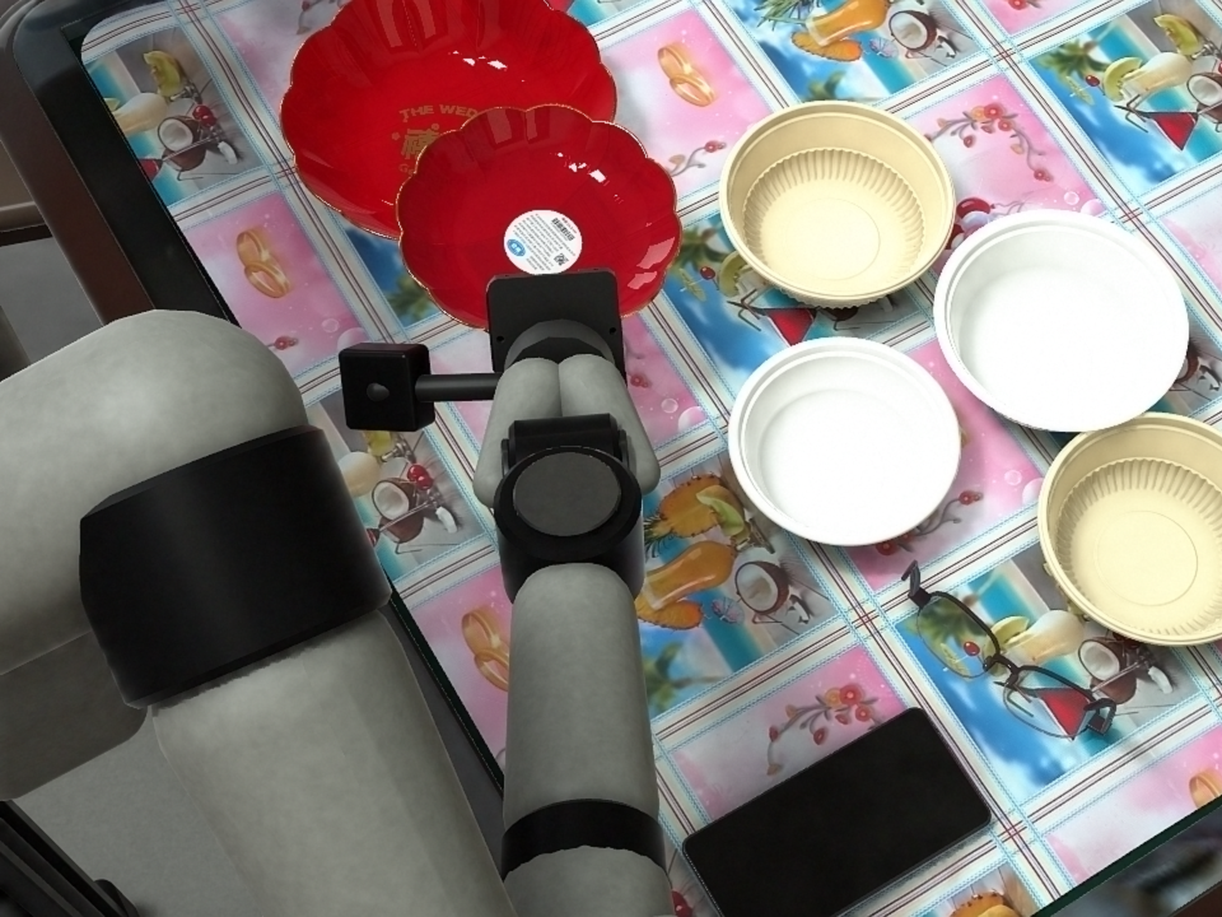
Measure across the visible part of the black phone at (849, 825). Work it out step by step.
Actual size ≈ 15.8 cm
Opposite edges: (713, 905), (959, 763)
Apparent size = √((959 - 713)² + (905 - 763)²) = 284 px
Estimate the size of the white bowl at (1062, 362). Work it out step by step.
Actual size ≈ 15.3 cm
Opposite edges: (934, 320), (1187, 320)
Apparent size = 1187 - 934 = 253 px
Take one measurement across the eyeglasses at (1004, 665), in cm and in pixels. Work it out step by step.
Actual size ≈ 13.5 cm
Opposite edges: (909, 598), (1102, 736)
Apparent size = √((1102 - 909)² + (736 - 598)²) = 237 px
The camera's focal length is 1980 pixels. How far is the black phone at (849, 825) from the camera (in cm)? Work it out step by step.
Distance from the camera = focal length × actual size / apparent size = 1980 × 15.8 / 284 = 110.2 cm
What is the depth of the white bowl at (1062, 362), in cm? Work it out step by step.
Distance from the camera = focal length × actual size / apparent size = 1980 × 15.3 / 253 = 119.7 cm
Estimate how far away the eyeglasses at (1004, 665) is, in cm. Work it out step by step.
Distance from the camera = focal length × actual size / apparent size = 1980 × 13.5 / 237 = 112.8 cm
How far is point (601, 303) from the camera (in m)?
1.009
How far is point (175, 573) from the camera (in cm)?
58.3
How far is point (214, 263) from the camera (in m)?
1.219
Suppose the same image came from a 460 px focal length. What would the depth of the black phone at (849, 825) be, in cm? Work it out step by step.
Distance from the camera = focal length × actual size / apparent size = 460 × 15.8 / 284 = 25.6 cm
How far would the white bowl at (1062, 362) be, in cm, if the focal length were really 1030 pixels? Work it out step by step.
Distance from the camera = focal length × actual size / apparent size = 1030 × 15.3 / 253 = 62.3 cm
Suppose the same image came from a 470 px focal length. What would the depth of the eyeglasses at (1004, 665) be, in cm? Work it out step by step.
Distance from the camera = focal length × actual size / apparent size = 470 × 13.5 / 237 = 26.8 cm
